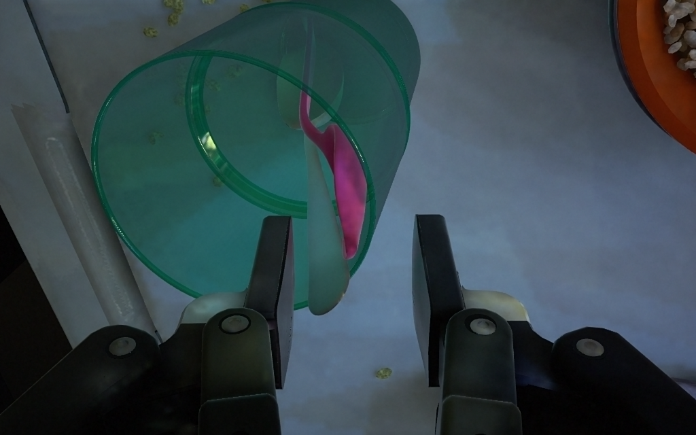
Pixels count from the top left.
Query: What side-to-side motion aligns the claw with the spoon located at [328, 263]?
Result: 0.007m left to line up with the spoon located at [328, 263].
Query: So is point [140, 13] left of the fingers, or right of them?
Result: Left.
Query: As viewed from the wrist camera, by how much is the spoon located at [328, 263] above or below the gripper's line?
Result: 0.024m down.
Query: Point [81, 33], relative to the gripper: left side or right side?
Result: The answer is left.
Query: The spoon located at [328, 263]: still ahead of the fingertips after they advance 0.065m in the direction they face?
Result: no
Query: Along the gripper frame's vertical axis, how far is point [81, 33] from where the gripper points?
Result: For the arm to point straight at point [81, 33], its up/down shift in the gripper's own frame is 0.011m down.
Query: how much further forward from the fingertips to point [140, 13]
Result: Around 0.196m forward.
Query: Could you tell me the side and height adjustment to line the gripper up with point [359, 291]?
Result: It needs 0.005m right and 0.141m down.
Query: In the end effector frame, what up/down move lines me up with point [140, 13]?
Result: 0.002m up in the tool frame.
